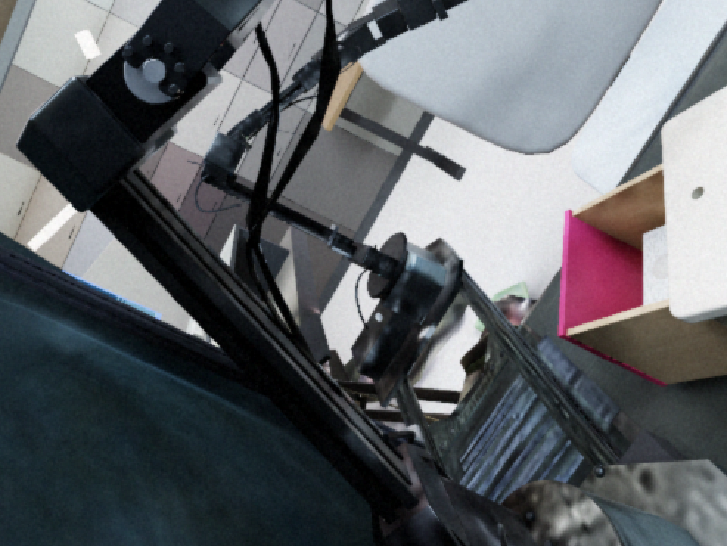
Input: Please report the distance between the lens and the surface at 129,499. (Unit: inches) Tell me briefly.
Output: Maybe 18.6 in.
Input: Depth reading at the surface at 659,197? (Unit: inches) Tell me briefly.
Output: 18.5 in.
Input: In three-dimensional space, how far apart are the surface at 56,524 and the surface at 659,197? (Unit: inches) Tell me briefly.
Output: The distance is about 20.2 in.
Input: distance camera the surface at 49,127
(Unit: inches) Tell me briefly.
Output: 7.8 in or so.
